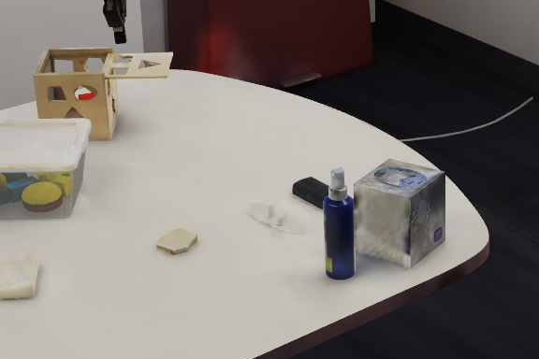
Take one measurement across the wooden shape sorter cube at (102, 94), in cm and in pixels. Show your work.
Real size ≈ 19.9 cm
Opposite edges: (102, 46), (102, 141)
Apparent size = 141 − 46 = 95 px
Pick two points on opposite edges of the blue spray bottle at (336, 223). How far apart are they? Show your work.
Real size ≈ 5.0 cm
Opposite edges: (323, 224), (354, 223)
Apparent size = √((354 − 323)² + (224 − 223)²) = 31 px
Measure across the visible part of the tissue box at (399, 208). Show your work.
Real size ≈ 18.2 cm
Opposite edges: (399, 160), (399, 265)
Apparent size = 265 − 160 = 105 px
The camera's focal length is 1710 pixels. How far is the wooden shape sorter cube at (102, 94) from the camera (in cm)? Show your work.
Distance from the camera = focal length × real size / apparent size = 1710 × 19.9 / 95 = 358.2 cm
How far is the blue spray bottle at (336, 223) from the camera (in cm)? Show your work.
Distance from the camera = focal length × real size / apparent size = 1710 × 5.0 / 31 = 275.8 cm
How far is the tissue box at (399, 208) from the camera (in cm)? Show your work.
Distance from the camera = focal length × real size / apparent size = 1710 × 18.2 / 105 = 296.4 cm
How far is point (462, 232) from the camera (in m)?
2.937
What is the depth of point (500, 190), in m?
4.734
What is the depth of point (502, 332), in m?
4.062
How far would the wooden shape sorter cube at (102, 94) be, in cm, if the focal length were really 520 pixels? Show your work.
Distance from the camera = focal length × real size / apparent size = 520 × 19.9 / 95 = 108.9 cm
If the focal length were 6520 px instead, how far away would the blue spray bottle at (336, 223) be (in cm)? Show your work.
Distance from the camera = focal length × real size / apparent size = 6520 × 5.0 / 31 = 1051.6 cm
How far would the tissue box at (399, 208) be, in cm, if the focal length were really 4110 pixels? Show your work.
Distance from the camera = focal length × real size / apparent size = 4110 × 18.2 / 105 = 712.4 cm
